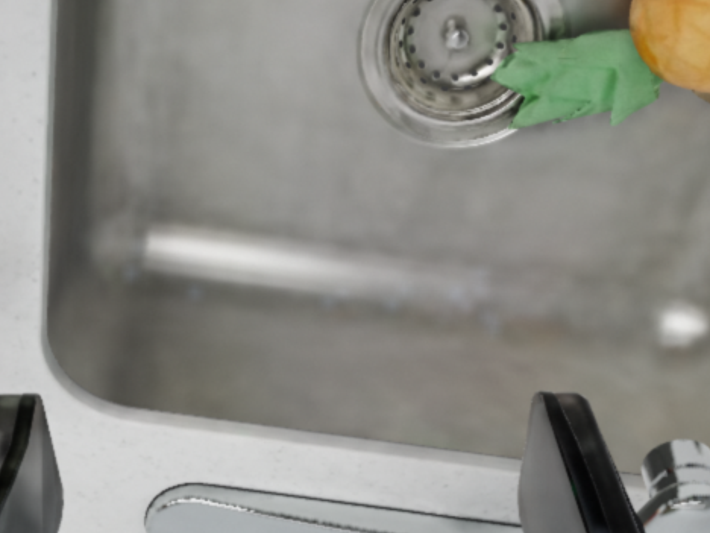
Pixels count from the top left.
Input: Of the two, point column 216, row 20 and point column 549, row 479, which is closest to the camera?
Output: point column 549, row 479
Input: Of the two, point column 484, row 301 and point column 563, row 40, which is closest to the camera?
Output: point column 563, row 40
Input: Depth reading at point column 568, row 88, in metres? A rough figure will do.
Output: 0.51
